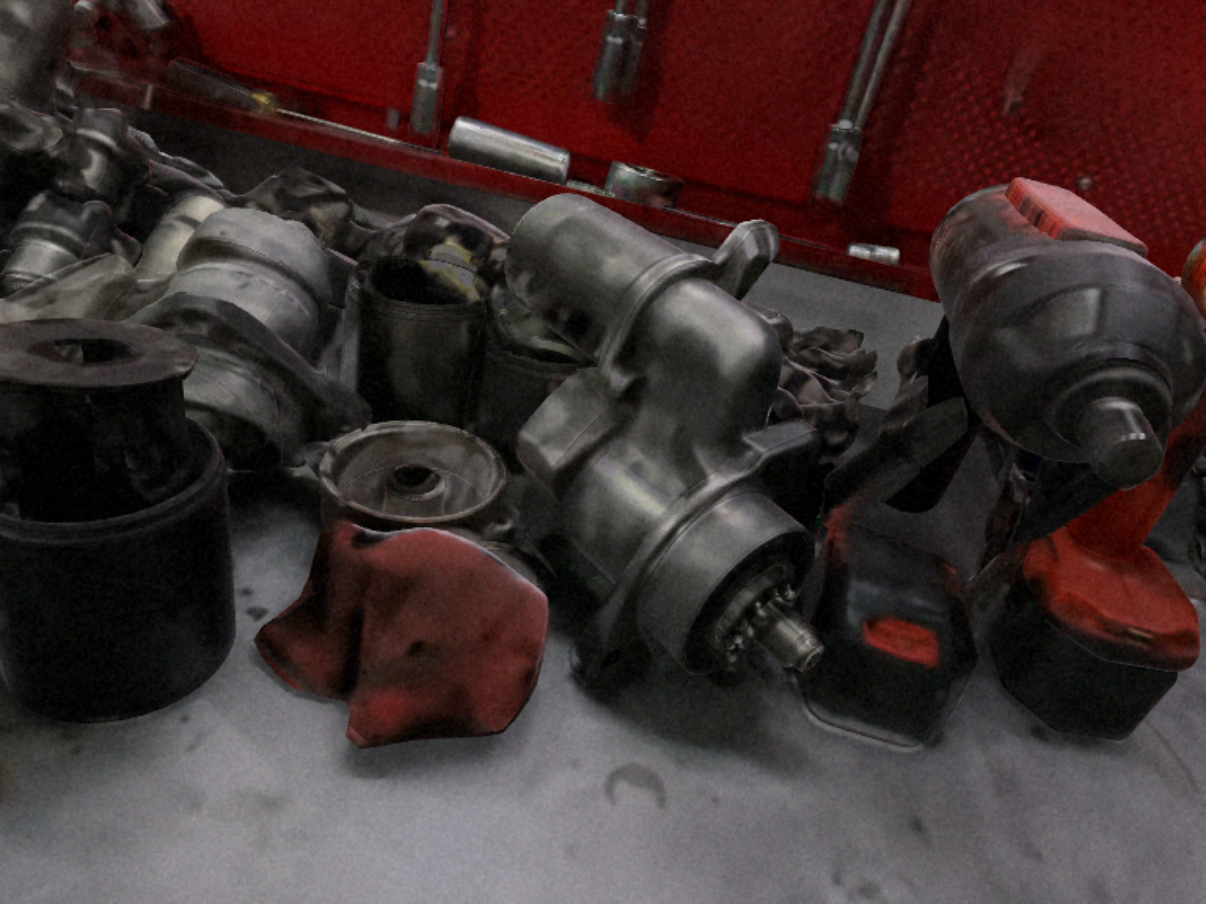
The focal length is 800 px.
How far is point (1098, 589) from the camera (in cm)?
36.8
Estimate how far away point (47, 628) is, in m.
0.259
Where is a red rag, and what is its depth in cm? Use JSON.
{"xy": [365, 614], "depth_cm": 31.1}
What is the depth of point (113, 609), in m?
0.261
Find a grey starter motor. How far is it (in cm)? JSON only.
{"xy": [705, 575], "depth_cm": 30.9}
